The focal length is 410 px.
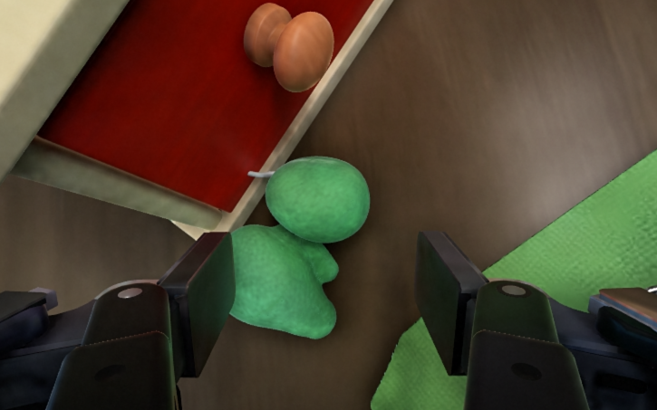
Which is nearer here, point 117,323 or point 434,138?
point 117,323

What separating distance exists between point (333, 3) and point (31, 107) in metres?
0.107

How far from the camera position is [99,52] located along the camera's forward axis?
0.285ft

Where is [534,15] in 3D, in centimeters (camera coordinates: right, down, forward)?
(8.2, -7.5, 16.3)

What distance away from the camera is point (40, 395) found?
0.217ft

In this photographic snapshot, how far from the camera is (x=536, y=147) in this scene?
153mm

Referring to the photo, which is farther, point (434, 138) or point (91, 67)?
point (434, 138)

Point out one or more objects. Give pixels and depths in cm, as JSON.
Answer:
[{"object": "green plush toy", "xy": [314, 195], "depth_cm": 13.6}]

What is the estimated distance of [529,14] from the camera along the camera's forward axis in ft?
0.538

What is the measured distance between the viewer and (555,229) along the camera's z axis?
143 millimetres

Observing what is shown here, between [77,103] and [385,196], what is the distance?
108 millimetres

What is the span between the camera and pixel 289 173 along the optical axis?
143 millimetres

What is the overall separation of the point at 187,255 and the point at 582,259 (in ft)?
0.418

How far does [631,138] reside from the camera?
146mm

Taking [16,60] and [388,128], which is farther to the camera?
[388,128]

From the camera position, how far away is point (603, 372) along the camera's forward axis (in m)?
0.066

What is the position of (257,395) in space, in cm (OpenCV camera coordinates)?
(-2.7, 7.4, 15.8)
